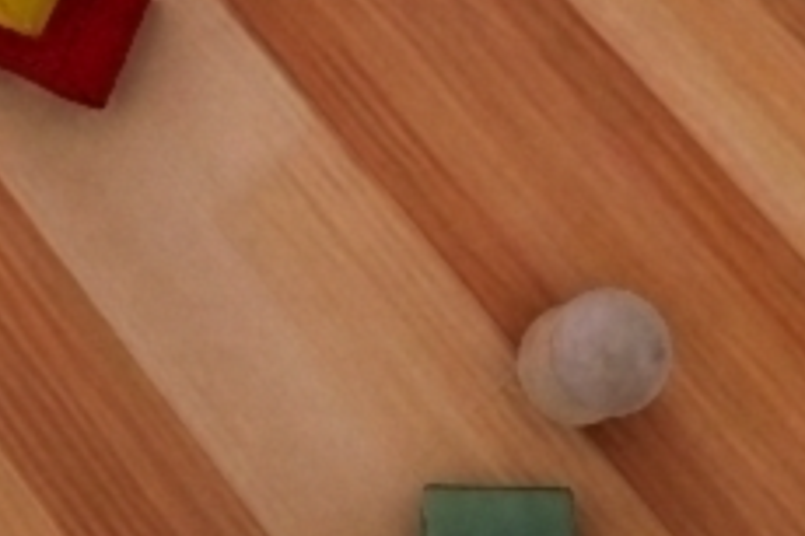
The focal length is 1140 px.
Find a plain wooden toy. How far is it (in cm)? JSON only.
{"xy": [607, 355], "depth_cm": 17.7}
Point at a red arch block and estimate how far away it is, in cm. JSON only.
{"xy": [96, 26], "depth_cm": 22.7}
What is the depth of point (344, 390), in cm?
23.3
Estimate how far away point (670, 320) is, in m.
0.238
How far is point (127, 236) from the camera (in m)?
0.240
